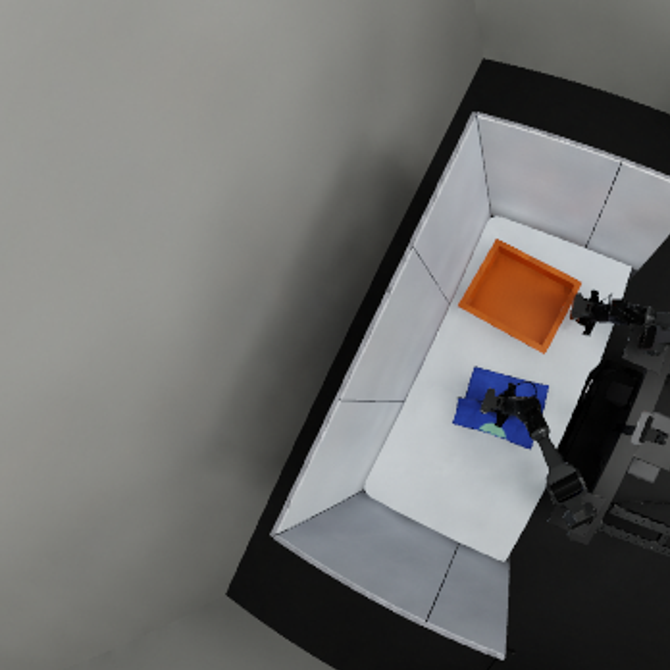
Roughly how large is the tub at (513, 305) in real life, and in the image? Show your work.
Physical span: about 35.1 cm
Opposite edges: (477, 270), (563, 318)
Span in pixels = sqrt((563 - 477)^2 + (318 - 270)^2) = 98 px
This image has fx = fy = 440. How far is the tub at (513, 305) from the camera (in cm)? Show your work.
Depth = focal length * physical span / span in pixels = 440 * 35.1 / 98 = 157.6 cm
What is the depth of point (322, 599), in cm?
204.5
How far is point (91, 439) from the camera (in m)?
1.019
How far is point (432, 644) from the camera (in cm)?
183.1
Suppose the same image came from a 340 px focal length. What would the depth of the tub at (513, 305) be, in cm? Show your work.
Depth = focal length * physical span / span in pixels = 340 * 35.1 / 98 = 121.8 cm
